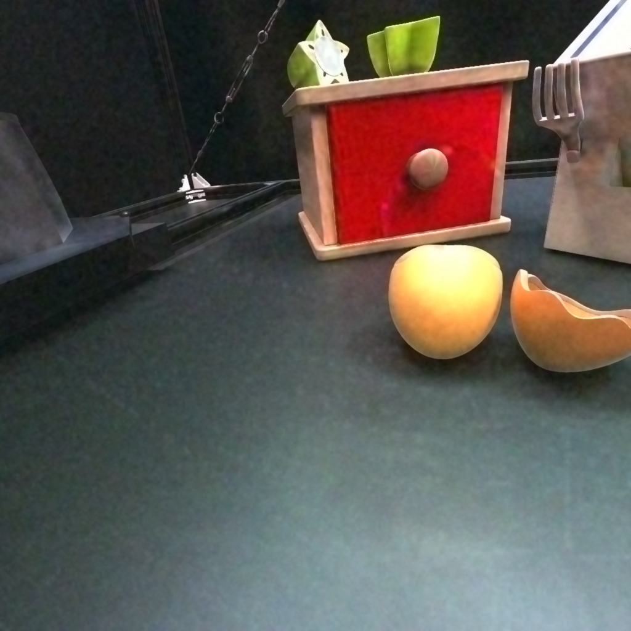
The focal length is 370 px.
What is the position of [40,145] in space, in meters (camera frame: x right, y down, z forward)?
(-0.305, -0.189, 0.414)

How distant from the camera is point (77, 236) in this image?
24.7 cm

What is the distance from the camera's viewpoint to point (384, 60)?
10.05 inches

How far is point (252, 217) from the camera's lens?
1.499ft

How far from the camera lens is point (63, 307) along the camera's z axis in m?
0.21

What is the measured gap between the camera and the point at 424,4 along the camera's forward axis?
0.44 metres

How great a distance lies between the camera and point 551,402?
0.392 ft

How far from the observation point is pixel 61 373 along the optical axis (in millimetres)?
172

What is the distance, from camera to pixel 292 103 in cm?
25.4

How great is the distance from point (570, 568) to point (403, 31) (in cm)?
27.8

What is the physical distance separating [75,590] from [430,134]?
0.896ft

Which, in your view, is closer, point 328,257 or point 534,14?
point 328,257

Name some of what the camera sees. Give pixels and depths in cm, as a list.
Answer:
- green toy star fruit [407, 51]: 24.2 cm
- fork [560, 123]: 18.8 cm
- eggshell [441, 288]: 12.9 cm
- red box [357, 166]: 24.5 cm

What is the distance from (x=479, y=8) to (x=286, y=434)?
53.7 cm

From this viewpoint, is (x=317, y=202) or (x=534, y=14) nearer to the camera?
(x=317, y=202)

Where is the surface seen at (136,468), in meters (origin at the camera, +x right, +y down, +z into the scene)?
(-0.055, 0.047, 0.115)

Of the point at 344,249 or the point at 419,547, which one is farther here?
the point at 344,249

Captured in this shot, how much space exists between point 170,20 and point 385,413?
66.9 centimetres
